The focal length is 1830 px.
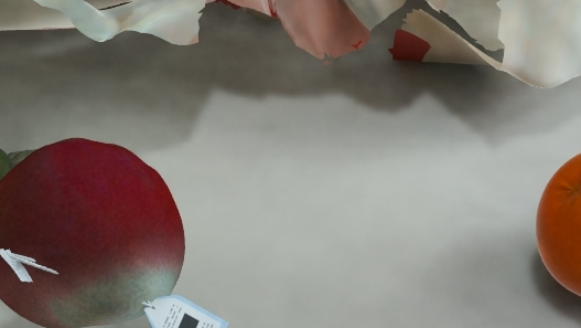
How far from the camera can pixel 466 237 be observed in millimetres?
869

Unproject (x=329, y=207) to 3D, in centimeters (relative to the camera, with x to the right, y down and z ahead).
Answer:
(1.9, 2.1, 88.1)

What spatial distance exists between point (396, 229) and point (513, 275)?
6.1 centimetres

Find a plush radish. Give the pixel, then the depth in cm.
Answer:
[65,207], 70.9 cm

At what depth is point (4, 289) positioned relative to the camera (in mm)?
723

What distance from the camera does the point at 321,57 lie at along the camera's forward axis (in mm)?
927

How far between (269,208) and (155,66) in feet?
0.412

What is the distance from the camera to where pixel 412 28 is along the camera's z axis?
954mm

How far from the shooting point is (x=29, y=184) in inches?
28.09

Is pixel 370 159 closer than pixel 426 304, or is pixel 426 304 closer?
pixel 426 304

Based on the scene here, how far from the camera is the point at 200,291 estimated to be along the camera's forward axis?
2.724 ft

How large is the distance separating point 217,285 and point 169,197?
102 mm

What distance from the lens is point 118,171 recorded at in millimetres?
725

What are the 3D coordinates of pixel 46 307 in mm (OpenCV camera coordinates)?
(-96, 56, 716)

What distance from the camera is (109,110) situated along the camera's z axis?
3.049 ft

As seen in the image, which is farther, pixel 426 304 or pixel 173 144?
pixel 173 144

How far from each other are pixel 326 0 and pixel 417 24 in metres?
0.059
